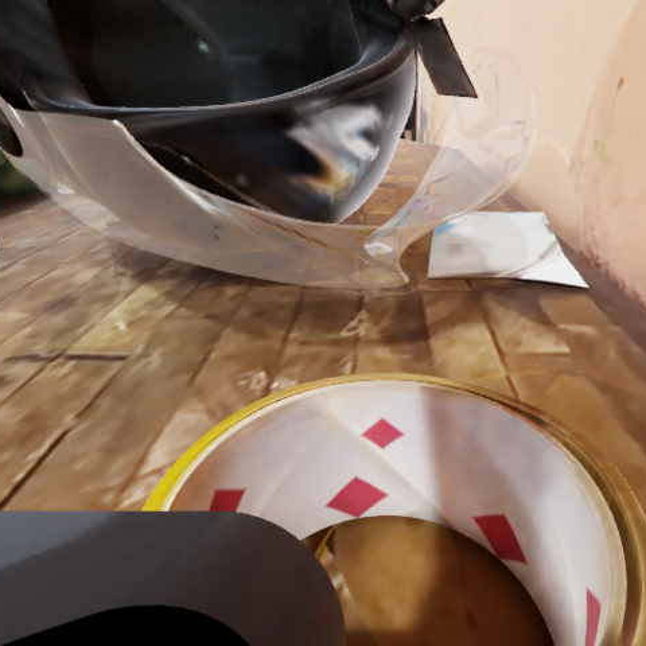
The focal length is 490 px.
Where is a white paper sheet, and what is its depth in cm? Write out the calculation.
Pixel: (530, 253)
Endpoints: (432, 242), (562, 251)
Size in the image = √((562 − 432)² + (251 − 242)²) = 130 px
True size ≈ 9.7 cm
Depth = focal length × true size ÷ size in the image = 490 × 9.7 ÷ 130 = 36.6 cm
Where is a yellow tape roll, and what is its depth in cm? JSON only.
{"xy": [608, 583], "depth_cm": 7.8}
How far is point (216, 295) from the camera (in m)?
0.30
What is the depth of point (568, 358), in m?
0.23
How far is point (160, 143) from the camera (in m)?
0.21
